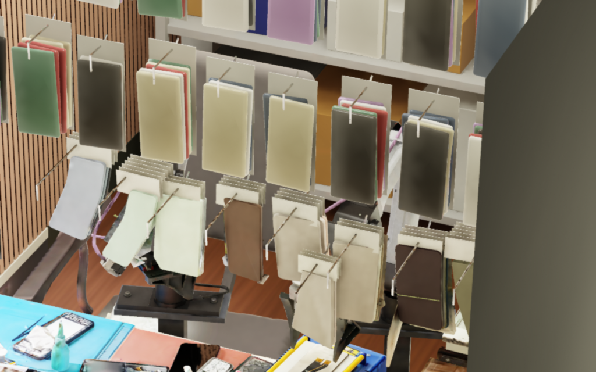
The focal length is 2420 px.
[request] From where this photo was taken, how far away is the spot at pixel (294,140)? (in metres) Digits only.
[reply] 3.96
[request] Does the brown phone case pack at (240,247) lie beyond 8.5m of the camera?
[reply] No
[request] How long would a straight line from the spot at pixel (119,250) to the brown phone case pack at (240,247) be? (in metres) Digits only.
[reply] 0.23
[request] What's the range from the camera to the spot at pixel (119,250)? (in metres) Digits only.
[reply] 4.33
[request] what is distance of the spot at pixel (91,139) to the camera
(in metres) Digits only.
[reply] 4.11
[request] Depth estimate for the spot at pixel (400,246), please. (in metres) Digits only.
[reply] 4.10
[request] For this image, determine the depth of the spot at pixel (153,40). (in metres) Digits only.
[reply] 4.04
